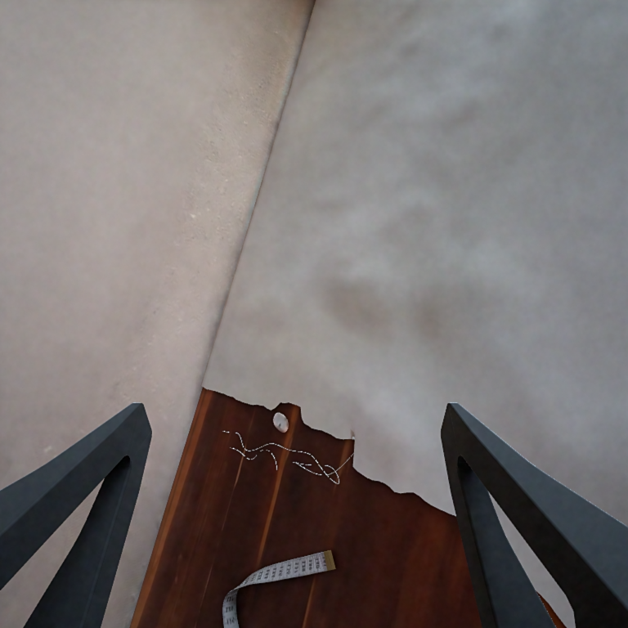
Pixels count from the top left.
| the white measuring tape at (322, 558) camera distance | 407 mm |
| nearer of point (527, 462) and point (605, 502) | Point (527, 462) |
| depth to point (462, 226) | 424 mm |
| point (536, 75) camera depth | 426 mm |
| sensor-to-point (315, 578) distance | 408 mm |
